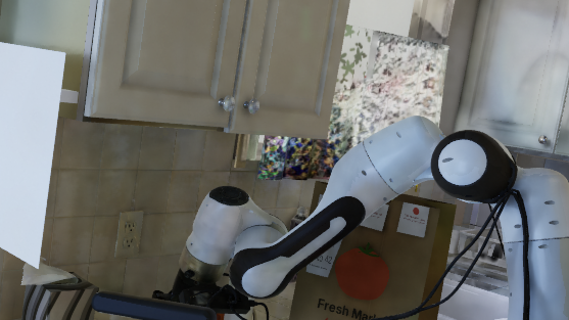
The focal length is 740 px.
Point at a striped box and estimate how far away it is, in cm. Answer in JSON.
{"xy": [53, 305], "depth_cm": 143.3}
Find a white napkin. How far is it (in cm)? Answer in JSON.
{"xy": [40, 276], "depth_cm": 144.4}
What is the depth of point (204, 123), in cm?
143.6
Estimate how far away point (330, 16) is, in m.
1.662
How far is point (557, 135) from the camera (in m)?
2.661
